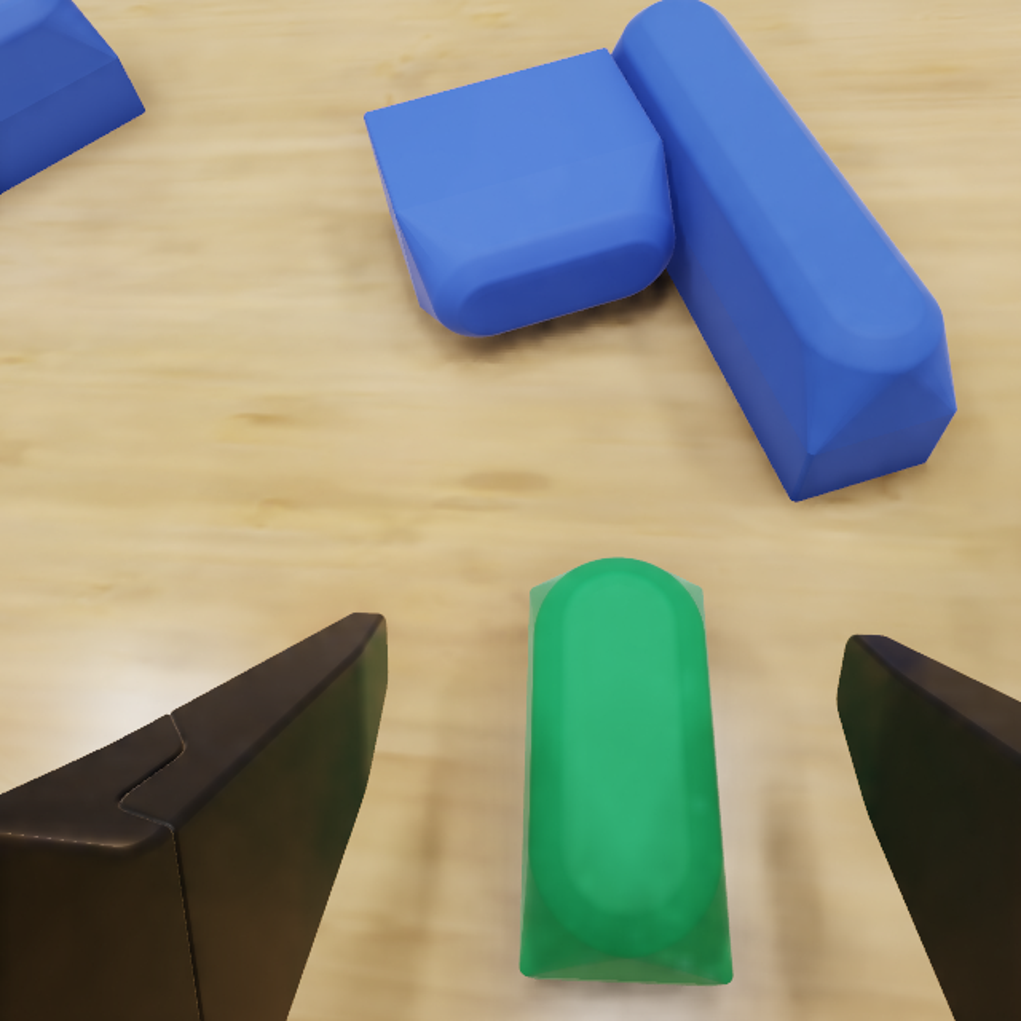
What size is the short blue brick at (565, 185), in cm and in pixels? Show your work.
True size ~ 6.3 cm
Endpoints: (397, 232), (665, 159)
Apparent size = sqrt((665 - 397)**2 + (232 - 159)**2) = 278 px
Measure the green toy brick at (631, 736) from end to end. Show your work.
True size ~ 6.1 cm
Endpoints: (625, 982), (637, 560)
Apparent size = sqrt((637 - 625)**2 + (982 - 560)**2) = 422 px
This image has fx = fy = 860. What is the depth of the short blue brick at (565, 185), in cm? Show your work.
Distance from the camera = focal length * true size / apparent size = 860 * 6.3 / 278 = 19.5 cm
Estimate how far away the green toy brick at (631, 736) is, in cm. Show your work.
Distance from the camera = focal length * true size / apparent size = 860 * 6.1 / 422 = 12.4 cm
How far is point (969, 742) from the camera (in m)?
0.08
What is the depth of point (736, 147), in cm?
18.3
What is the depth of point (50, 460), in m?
0.21
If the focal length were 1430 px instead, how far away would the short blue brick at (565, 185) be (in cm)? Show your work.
Distance from the camera = focal length * true size / apparent size = 1430 * 6.3 / 278 = 32.4 cm
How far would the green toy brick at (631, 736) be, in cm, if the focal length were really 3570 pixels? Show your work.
Distance from the camera = focal length * true size / apparent size = 3570 * 6.1 / 422 = 51.6 cm
